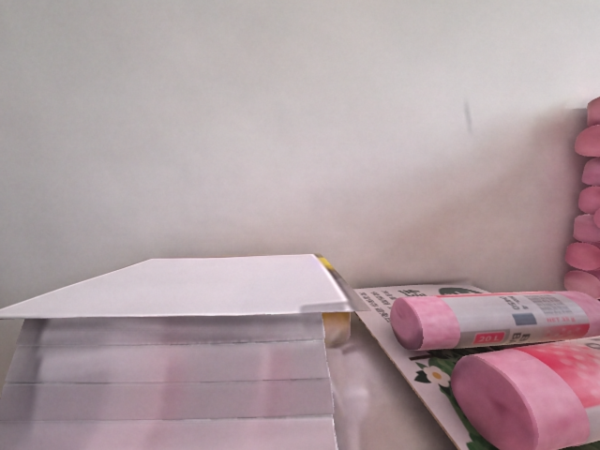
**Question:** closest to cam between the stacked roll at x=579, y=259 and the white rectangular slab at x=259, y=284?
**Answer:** white rectangular slab

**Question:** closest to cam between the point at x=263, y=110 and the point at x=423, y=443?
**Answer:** point at x=423, y=443

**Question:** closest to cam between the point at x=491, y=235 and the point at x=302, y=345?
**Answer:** point at x=302, y=345

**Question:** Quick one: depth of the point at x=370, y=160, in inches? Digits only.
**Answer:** 7.4

